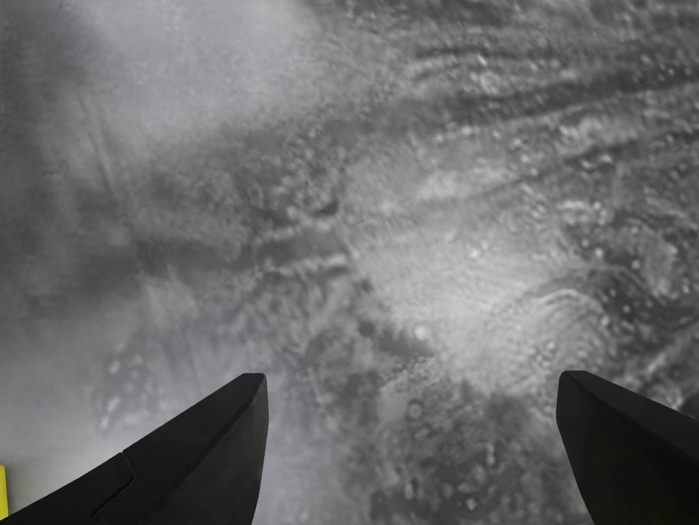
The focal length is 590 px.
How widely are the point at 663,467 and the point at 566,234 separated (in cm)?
15.1

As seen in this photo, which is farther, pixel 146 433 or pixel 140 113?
pixel 140 113

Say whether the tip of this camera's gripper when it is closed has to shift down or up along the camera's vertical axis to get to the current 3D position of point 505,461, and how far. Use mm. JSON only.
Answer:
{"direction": "down", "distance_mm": 40}

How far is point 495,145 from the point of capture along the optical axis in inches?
8.95

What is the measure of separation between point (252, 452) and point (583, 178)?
17.7 cm

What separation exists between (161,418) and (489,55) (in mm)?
185

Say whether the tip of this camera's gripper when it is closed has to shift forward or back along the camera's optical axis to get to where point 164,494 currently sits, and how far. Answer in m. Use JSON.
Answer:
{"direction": "back", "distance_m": 0.045}

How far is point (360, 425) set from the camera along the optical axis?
0.197 meters

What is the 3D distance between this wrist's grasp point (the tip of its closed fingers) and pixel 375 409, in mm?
94

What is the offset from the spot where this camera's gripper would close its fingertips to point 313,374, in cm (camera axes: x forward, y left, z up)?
(9.5, 2.4, -1.3)

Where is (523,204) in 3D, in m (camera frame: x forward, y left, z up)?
(0.220, -0.064, 0.021)

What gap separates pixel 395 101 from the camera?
234mm

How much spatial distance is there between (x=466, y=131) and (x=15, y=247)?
0.174m

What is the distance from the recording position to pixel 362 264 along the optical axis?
214mm

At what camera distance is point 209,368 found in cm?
20.4

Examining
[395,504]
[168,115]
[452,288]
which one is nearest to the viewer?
[395,504]

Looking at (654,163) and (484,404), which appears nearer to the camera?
(484,404)

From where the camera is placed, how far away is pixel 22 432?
199 mm

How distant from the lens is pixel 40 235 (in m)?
0.220

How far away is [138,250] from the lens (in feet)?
0.713

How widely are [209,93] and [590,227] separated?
0.508ft

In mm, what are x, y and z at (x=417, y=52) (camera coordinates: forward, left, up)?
(240, -27, 85)

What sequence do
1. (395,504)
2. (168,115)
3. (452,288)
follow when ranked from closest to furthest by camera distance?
(395,504), (452,288), (168,115)

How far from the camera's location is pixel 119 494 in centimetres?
6.3

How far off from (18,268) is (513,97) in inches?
7.77

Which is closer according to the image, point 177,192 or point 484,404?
point 484,404

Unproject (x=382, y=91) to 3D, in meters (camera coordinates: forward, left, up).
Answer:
(0.235, -0.013, 0.067)
